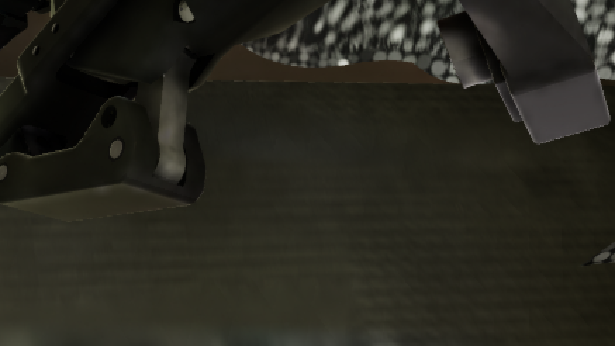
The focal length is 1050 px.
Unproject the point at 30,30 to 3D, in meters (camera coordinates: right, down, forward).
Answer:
(-0.166, -0.085, 0.610)

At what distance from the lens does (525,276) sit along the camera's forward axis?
119.1cm

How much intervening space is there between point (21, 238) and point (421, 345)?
1.379ft

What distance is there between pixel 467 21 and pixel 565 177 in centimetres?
104.9

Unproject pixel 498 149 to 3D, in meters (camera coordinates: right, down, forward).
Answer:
(0.230, -0.030, 1.312)

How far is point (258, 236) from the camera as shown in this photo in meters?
1.131

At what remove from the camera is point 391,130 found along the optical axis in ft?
4.225

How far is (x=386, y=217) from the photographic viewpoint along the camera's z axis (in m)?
1.195

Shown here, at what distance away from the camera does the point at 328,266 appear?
3.706ft

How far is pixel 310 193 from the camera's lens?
1189mm

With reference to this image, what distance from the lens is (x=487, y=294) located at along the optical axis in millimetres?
1161

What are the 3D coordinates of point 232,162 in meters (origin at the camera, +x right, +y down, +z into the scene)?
(-0.085, -0.012, 1.190)

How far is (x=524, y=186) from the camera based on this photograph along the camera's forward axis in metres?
1.281

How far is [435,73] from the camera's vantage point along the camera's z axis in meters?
0.564
